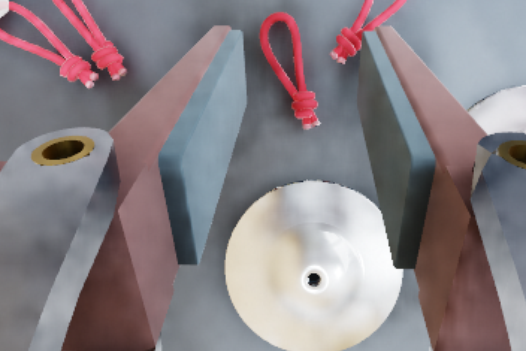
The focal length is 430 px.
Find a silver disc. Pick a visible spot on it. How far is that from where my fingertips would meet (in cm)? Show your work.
Where the fingertips would meet: at (301, 69), depth ≈ 10.8 cm
Silver disc: at (356, 269), depth ≈ 12.4 cm
Forward = object depth − fingertip depth = 12.4 − 10.8 = 1.6 cm
Right of the fingertips ≈ 1.6 cm
Down from the fingertips ≈ 5.4 cm
Distance = √(forward² + right² + down²) = √(1.6² + 1.6² + 5.4²) = 5.9 cm
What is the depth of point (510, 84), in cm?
12.7
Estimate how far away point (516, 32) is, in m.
0.125
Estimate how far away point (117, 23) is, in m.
0.128
